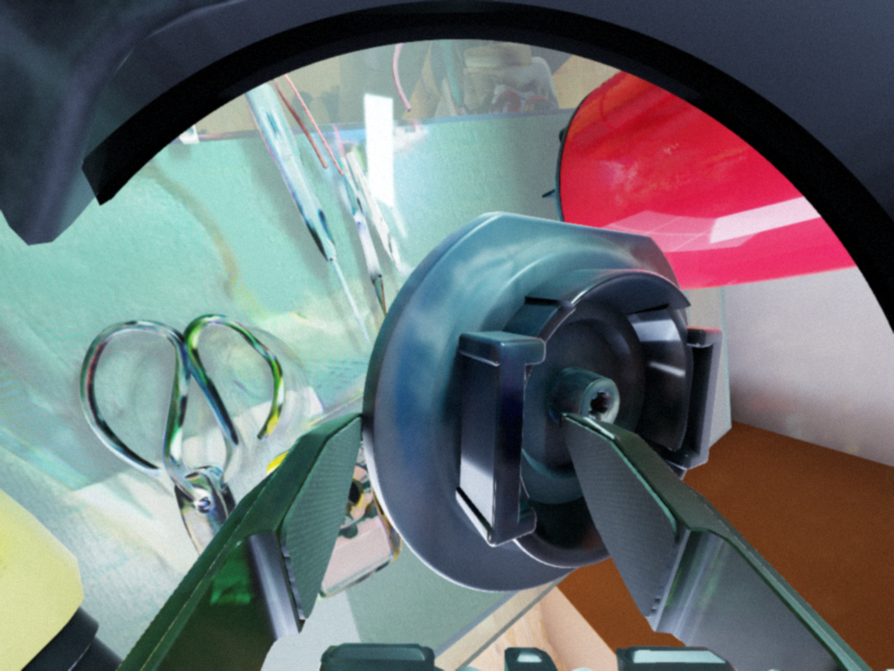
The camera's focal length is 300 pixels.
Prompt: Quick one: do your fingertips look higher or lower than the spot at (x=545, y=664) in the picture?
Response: Higher

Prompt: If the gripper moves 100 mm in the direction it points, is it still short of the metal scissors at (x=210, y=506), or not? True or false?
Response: False

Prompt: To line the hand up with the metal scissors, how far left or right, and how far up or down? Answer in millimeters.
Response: Left 159 mm; down 103 mm

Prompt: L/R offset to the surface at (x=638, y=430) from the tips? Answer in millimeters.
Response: Right 89 mm

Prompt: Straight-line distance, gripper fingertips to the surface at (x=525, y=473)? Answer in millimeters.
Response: 39 mm

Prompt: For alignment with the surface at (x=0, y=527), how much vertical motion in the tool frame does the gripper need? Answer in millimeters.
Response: Down 70 mm

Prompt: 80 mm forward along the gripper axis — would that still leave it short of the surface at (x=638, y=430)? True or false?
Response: False

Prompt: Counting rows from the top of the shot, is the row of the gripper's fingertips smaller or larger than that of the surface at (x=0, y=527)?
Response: Smaller

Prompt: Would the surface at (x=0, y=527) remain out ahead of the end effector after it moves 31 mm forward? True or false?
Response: False

